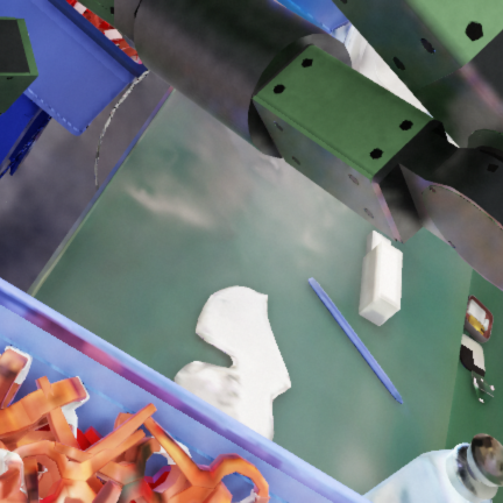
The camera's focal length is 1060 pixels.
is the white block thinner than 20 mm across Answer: no
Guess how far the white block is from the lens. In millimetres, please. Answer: 966
